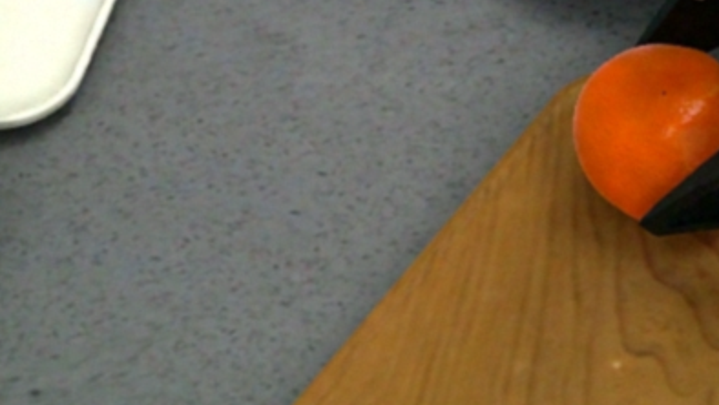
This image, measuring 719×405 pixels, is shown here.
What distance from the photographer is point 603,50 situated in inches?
56.30

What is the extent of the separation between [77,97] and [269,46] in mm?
87

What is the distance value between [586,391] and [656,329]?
1.60 inches

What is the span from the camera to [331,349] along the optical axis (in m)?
1.325

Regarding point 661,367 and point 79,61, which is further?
point 79,61

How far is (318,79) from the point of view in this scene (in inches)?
56.70

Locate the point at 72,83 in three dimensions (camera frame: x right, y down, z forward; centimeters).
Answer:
(-12.5, -5.2, 143.4)

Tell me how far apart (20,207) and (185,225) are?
0.074 metres

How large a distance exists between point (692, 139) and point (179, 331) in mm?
226

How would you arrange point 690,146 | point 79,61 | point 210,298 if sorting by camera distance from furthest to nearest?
point 79,61 > point 210,298 > point 690,146

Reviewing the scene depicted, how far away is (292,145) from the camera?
141.3 centimetres

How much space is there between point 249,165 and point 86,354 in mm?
121

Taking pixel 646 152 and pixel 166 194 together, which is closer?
pixel 646 152

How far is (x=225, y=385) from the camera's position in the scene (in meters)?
1.318

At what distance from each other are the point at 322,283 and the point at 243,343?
4.4 cm

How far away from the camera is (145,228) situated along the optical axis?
138.8 cm

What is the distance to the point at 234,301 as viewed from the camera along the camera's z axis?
1351 mm

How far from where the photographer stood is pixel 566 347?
1287 millimetres

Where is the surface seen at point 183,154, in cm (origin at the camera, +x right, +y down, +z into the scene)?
(-7.6, -2.1, 141.7)

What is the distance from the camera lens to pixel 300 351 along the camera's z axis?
1327 millimetres

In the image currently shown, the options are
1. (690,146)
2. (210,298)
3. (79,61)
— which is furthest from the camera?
(79,61)

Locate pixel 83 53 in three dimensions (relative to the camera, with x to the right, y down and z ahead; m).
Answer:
(-0.121, -0.065, 1.447)
